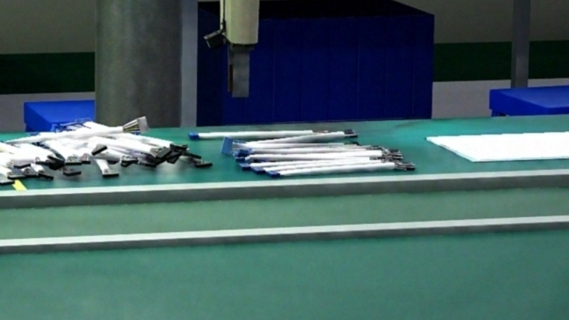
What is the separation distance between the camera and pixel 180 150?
175.75 inches

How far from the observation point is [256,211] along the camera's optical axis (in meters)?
4.169

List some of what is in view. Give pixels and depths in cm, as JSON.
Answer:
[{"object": "white paper sheets", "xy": [531, 148], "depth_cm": 466.0}, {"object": "white cable", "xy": [203, 135], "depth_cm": 470.6}]

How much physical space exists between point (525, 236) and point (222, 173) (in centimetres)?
62.0

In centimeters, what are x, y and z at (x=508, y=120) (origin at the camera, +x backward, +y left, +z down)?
(-495.0, -39.4, -6.9)

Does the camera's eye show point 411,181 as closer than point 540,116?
Yes

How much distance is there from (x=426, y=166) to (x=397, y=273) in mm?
778

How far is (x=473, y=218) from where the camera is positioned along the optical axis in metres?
4.143

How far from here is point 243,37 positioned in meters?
4.617

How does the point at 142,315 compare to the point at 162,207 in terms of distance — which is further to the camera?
the point at 162,207

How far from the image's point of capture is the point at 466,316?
3.511m

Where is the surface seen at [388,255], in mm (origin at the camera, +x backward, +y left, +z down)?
(-3854, -143, 130)

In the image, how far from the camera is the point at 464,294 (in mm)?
3627

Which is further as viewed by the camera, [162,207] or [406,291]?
[162,207]

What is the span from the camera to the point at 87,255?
3.815 metres

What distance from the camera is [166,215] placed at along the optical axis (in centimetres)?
412.6

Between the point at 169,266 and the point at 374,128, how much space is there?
1149 mm

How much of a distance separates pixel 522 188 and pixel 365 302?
85.4cm
